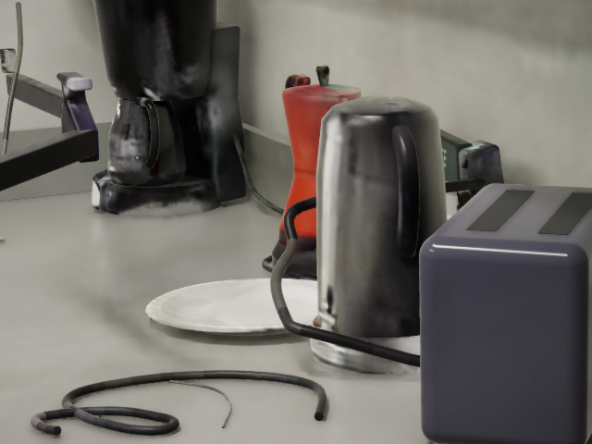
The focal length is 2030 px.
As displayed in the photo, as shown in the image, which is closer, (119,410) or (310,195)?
(119,410)

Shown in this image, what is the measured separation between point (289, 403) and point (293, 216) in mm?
251

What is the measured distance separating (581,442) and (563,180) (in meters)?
0.422

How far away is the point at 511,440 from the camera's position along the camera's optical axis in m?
1.820

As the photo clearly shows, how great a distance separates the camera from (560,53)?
213.2cm

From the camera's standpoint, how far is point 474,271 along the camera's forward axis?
1796 millimetres

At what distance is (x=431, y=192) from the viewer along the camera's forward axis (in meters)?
2.089

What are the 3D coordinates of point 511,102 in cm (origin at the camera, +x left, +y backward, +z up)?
(-23.7, -223.8, 13.2)

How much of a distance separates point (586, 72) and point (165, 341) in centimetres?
53.9

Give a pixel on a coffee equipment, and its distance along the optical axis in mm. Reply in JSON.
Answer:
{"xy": [137, 131], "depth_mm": 2812}

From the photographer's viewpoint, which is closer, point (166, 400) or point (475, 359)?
point (475, 359)

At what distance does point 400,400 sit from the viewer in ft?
6.523

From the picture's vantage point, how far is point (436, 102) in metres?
2.400

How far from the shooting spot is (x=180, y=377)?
2.064m

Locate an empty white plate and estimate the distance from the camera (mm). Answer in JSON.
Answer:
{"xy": [189, 309], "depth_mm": 2329}

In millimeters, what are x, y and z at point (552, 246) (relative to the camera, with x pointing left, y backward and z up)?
(-225, -1779, -21)

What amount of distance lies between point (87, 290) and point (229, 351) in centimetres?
32.6

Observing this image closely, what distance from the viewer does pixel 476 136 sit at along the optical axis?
2318 mm

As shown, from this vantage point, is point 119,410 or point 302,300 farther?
point 302,300
